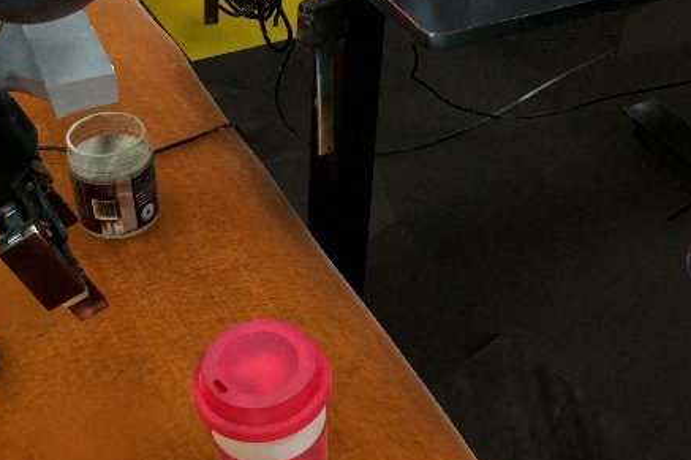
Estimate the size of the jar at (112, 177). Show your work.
True size: about 13.0 cm
Edges: (103, 112), (121, 238)
Apparent size = sqrt((121 - 103)^2 + (238 - 112)^2) = 127 px
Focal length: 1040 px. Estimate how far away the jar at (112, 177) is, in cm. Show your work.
Distance from the camera = focal length * true size / apparent size = 1040 * 13.0 / 127 = 106.5 cm
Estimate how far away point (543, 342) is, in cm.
159.9
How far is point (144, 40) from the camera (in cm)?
143.7
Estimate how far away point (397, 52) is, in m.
2.25
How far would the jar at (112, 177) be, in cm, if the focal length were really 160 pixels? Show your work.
Distance from the camera = focal length * true size / apparent size = 160 * 13.0 / 127 = 16.4 cm
